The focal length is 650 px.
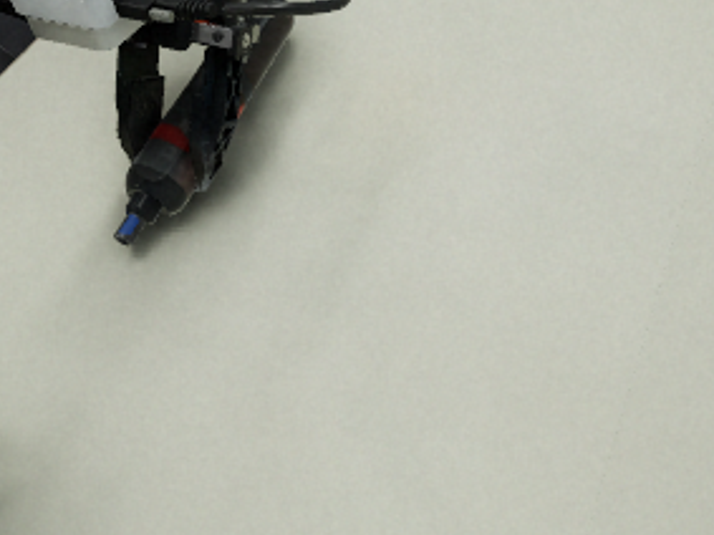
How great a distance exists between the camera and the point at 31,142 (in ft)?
1.193

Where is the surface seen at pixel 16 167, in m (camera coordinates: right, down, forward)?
(-0.193, -0.058, 0.357)

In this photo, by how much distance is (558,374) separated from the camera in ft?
1.095

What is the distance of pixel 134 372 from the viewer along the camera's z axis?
1.044 ft

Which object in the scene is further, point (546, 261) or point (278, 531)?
point (546, 261)

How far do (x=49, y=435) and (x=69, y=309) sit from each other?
0.061m

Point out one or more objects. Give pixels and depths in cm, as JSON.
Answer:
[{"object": "electric screwdriver", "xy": [160, 160], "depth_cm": 32.8}]

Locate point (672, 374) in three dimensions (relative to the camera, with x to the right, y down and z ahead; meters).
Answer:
(0.156, 0.050, 0.338)

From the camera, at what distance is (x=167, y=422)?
310 millimetres

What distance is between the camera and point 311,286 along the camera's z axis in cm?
34.2

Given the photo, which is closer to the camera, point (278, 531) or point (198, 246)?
point (278, 531)

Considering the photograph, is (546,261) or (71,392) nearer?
(71,392)

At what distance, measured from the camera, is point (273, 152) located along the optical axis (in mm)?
373

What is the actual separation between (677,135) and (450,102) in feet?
0.458

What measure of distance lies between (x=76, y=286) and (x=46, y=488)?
0.313 feet

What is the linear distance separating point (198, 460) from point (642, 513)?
0.202 m

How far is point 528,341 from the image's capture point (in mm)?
339

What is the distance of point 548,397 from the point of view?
32.9cm
